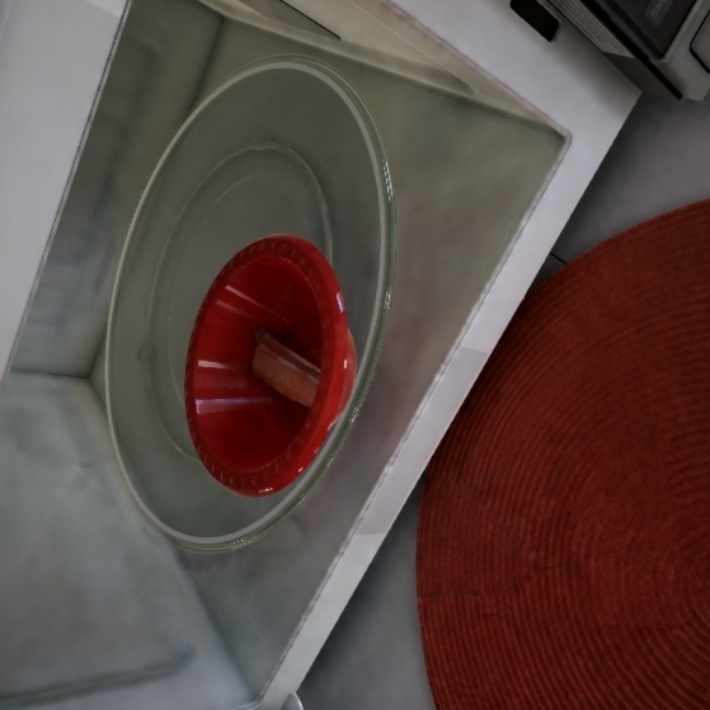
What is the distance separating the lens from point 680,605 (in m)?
0.306

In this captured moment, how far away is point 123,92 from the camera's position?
0.590 m

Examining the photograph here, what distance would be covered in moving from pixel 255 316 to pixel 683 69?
263mm

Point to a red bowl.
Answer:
[249,440]

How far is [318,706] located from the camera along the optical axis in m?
0.465

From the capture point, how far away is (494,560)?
37.8cm

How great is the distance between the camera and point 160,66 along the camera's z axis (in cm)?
59.3

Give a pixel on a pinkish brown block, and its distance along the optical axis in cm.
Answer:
[278, 357], 40.1 cm

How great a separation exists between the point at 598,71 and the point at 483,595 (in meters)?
0.282

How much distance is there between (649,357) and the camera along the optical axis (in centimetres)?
33.3

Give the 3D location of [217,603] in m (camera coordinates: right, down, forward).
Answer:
(-0.101, 0.182, 0.478)

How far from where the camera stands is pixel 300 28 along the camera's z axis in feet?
1.504

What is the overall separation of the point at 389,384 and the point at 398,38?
18.5 centimetres

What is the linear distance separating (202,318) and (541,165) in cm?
21.9

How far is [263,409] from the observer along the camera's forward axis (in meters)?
0.418

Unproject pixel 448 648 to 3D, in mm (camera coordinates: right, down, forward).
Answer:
(56, 174, 391)

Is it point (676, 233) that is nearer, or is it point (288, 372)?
point (676, 233)

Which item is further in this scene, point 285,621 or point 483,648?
point 285,621

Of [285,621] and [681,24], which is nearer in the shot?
[681,24]
